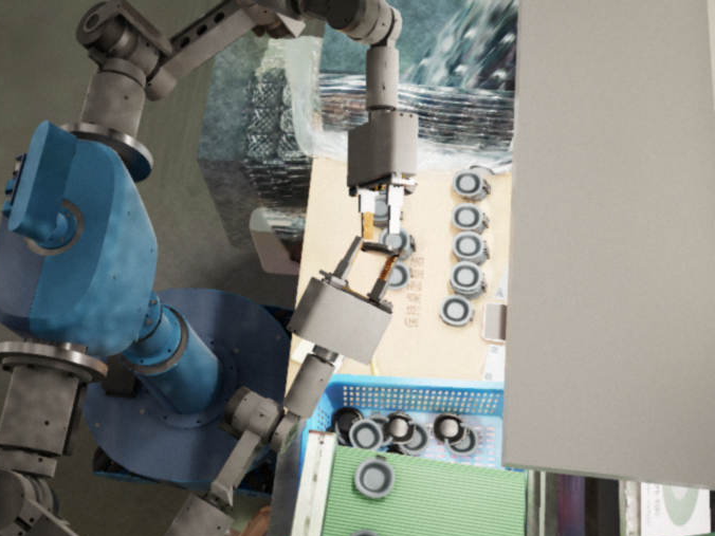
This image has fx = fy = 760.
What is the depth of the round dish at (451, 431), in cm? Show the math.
Real size ≈ 6.1 cm
Endpoints: (451, 412), (451, 445)
Size in the image = 445 - 412 = 33 px
Distance from the camera = focal length × real size / size in the image = 760 × 6.1 / 33 = 140.5 cm
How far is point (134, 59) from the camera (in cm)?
129.0
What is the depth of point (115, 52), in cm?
127.0
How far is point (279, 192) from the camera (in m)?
1.993
